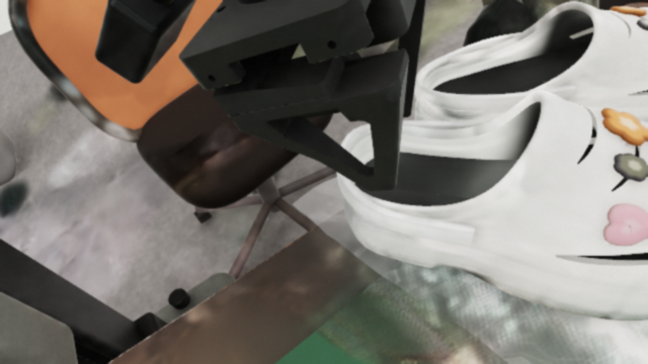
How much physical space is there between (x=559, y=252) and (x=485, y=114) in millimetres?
129

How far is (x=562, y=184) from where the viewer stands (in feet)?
0.674

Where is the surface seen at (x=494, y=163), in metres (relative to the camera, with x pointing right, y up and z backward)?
(0.129, 0.014, -0.297)

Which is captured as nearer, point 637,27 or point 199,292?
point 637,27

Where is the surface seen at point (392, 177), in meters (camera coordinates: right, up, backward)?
(0.031, 0.002, -0.176)

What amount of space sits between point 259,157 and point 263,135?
656 mm

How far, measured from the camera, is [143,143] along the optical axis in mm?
913

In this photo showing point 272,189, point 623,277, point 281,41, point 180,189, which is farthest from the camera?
point 272,189

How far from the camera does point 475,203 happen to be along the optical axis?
23.0 cm

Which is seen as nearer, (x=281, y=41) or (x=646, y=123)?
(x=281, y=41)

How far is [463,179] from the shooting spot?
29.7cm

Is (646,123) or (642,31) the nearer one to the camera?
(646,123)

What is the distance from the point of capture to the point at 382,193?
30.1 cm

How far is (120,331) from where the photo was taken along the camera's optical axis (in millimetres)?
687

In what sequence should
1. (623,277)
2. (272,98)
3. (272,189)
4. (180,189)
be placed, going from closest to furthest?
(272,98) → (623,277) → (180,189) → (272,189)

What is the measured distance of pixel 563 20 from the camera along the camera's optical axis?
0.327m

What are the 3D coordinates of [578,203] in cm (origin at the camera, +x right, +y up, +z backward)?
(13.3, -1.1, -20.5)

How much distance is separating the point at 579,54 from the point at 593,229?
232mm

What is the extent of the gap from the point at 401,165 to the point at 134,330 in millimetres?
664

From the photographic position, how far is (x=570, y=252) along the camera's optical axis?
21.8 cm

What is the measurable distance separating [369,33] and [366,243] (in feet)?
0.689

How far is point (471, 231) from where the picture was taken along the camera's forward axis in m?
0.237
